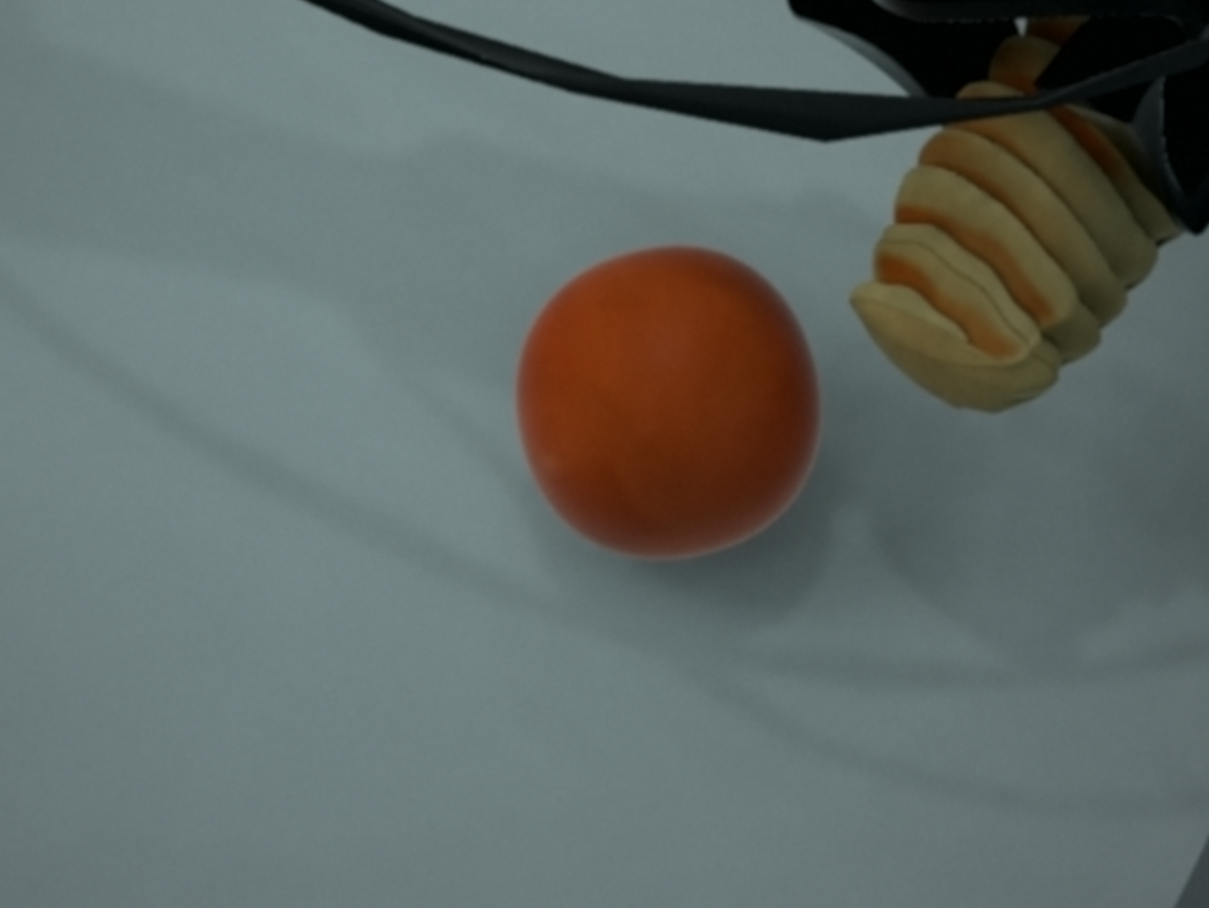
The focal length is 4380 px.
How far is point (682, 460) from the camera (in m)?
1.038
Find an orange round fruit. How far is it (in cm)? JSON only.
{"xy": [645, 348], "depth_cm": 103.9}
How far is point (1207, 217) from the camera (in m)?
1.017
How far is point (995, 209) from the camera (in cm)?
100.5
